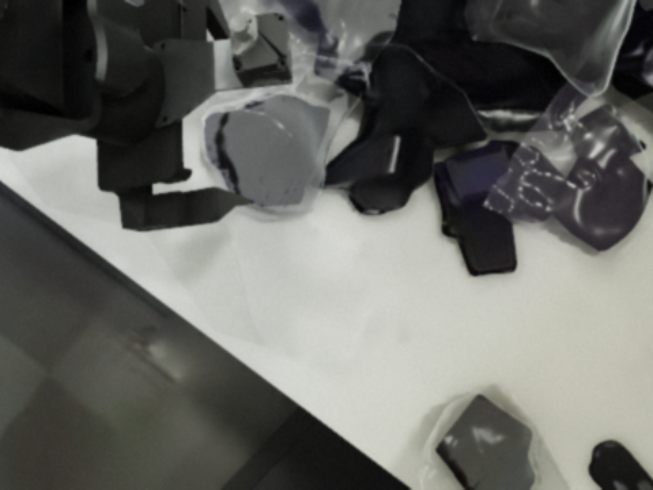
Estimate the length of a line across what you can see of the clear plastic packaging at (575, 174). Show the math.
Real size ≈ 12.4 cm
Endpoints: (522, 138), (651, 225)
Apparent size = √((651 - 522)² + (225 - 138)²) = 156 px
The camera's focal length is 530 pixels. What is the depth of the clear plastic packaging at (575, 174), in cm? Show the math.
Distance = focal length · real size / apparent size = 530 · 12.4 / 156 = 42.1 cm
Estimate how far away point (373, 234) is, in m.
0.44
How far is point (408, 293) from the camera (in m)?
0.44
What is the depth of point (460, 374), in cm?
43.2
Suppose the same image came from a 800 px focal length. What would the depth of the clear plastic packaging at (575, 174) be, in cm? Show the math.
Distance = focal length · real size / apparent size = 800 · 12.4 / 156 = 63.6 cm
